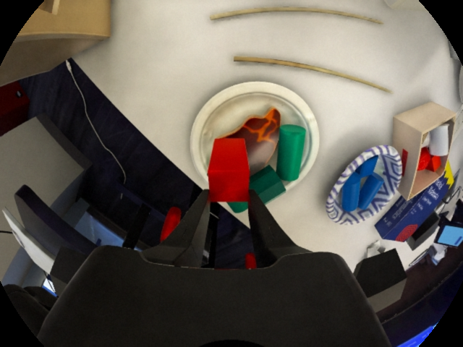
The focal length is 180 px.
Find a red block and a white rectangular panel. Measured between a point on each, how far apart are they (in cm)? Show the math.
Red block: at (225, 156), depth ≈ 13.7 cm
White rectangular panel: at (49, 254), depth ≈ 12.2 cm
Offset in the image plane ≈ 26.1 cm
Depth offset = 13.7 − 12.2 = 1.5 cm
Total distance = √(offset in the image plane² + depth offset²) = √(26.1² + 1.5²) = 26.1 cm
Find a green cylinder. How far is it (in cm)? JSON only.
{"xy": [288, 168], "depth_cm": 18.9}
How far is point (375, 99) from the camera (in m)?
0.166
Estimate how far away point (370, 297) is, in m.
0.043
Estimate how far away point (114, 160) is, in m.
1.075
